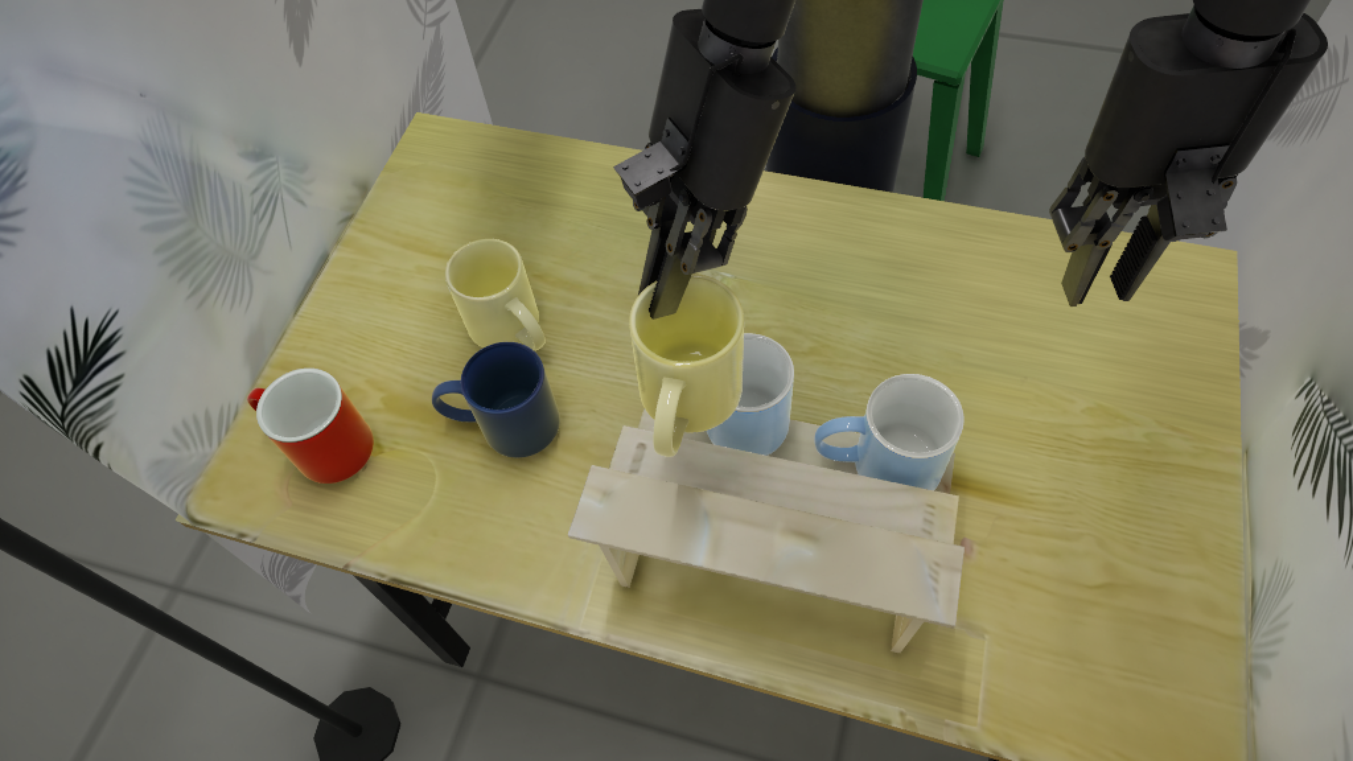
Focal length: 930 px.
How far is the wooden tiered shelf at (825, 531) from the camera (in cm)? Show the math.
True size ≈ 29.5 cm
Edge pixels: (585, 483), (963, 560)
Size in pixels = √((963 - 585)² + (560 - 483)²) = 386 px
Depth = focal length × true size / size in pixels = 930 × 29.5 / 386 = 71.1 cm
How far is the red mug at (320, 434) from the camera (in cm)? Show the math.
True size ≈ 12.0 cm
Edge pixels: (279, 377), (350, 476)
Size in pixels = √((350 - 279)² + (476 - 377)²) = 122 px
Depth = focal length × true size / size in pixels = 930 × 12.0 / 122 = 91.5 cm
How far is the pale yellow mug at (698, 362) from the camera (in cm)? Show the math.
True size ≈ 7.6 cm
Edge pixels: (637, 372), (742, 356)
Size in pixels = √((742 - 637)² + (372 - 356)²) = 106 px
Depth = focal length × true size / size in pixels = 930 × 7.6 / 106 = 66.7 cm
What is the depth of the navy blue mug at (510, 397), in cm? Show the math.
True size ≈ 11.7 cm
Edge pixels: (465, 367), (558, 430)
Size in pixels = √((558 - 465)² + (430 - 367)²) = 112 px
Depth = focal length × true size / size in pixels = 930 × 11.7 / 112 = 97.2 cm
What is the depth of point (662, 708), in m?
1.53
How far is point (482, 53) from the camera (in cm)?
238.5
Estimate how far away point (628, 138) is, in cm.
220.0
